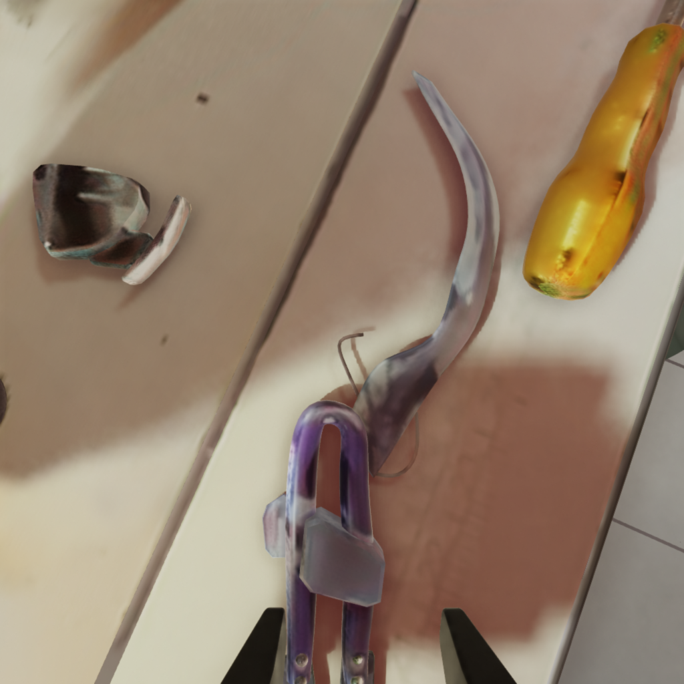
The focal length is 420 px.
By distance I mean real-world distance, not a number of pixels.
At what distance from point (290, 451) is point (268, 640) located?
0.145ft

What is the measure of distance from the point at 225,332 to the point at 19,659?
0.107 m

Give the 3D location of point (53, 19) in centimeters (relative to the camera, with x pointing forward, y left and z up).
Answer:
(14.2, 9.8, 11.0)

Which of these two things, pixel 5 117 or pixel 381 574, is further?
pixel 5 117

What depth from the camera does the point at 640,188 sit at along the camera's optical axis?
112 mm

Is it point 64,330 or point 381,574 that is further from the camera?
point 64,330

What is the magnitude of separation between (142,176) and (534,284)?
12.6 centimetres

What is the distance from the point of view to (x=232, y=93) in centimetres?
13.8

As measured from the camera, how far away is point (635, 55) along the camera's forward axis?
0.125 metres

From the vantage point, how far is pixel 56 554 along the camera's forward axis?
0.393 feet

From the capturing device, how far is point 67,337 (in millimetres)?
128

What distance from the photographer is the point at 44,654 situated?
0.382 feet

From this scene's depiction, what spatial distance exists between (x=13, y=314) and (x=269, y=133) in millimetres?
98

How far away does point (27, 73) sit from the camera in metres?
0.139

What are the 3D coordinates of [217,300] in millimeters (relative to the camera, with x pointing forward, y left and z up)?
(129, 38, 13)

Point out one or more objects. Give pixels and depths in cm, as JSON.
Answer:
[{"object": "yellow handled screwdriver", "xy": [591, 184], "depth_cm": 11.1}, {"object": "purple thread snips", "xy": [350, 570], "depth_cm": 10.6}, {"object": "small metal sewing attachment", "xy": [93, 213], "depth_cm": 12.5}]

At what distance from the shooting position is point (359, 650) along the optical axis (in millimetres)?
108
